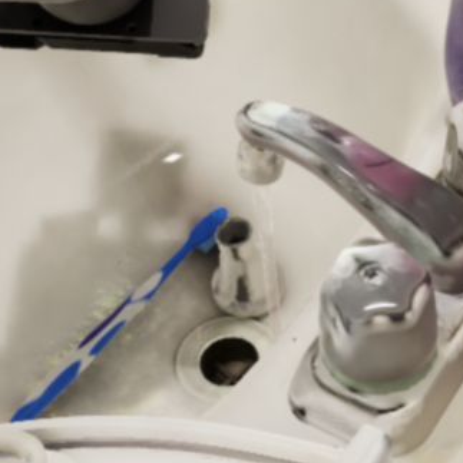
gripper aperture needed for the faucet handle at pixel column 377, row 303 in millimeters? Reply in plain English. Probably around 45mm.
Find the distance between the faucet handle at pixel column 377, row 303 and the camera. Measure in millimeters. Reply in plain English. Roughly 454mm from the viewpoint.
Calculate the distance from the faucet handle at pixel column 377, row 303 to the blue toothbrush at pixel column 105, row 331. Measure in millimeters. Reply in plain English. That's roughly 269mm.
